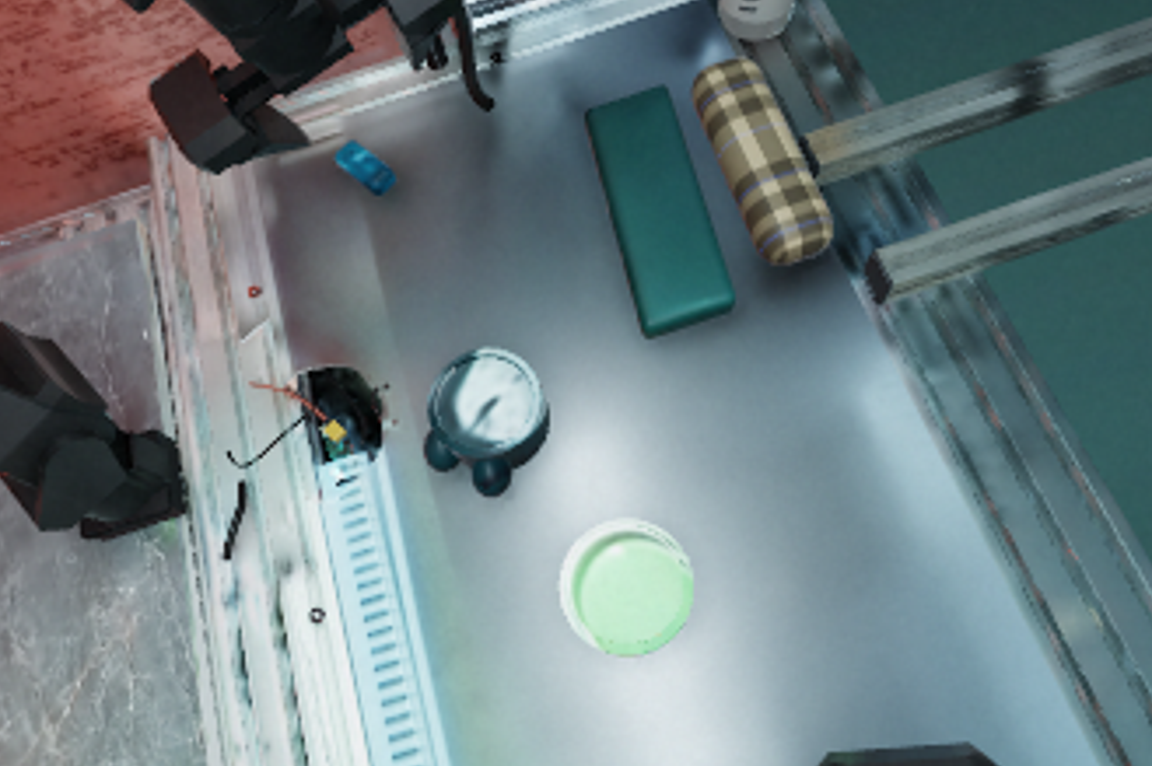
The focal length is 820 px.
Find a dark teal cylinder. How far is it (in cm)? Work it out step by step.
Location: (495, 435)
Edge pixels: (430, 389), (539, 447)
Size in the image = √((539 - 430)² + (447 - 389)²) = 123 px
Real size ≈ 8.2 cm
Distance from the camera = focal length × real size / size in the image = 820 × 8.2 / 123 = 54.7 cm
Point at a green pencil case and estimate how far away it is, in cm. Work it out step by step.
Location: (642, 215)
Edge pixels: (613, 226), (702, 197)
Size in the image = √((702 - 613)² + (226 - 197)²) = 94 px
Real size ≈ 6.9 cm
Distance from the camera = focal length × real size / size in the image = 820 × 6.9 / 94 = 60.2 cm
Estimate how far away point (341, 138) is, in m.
0.686
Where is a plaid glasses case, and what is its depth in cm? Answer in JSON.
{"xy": [726, 89], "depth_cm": 60.8}
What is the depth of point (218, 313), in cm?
64.3
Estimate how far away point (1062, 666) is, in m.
0.492
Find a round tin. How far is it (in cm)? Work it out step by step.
Location: (611, 596)
Edge pixels: (626, 518), (626, 657)
Size in the image = 657 - 518 = 139 px
Real size ≈ 8.4 cm
Distance from the camera = focal length × real size / size in the image = 820 × 8.4 / 139 = 49.6 cm
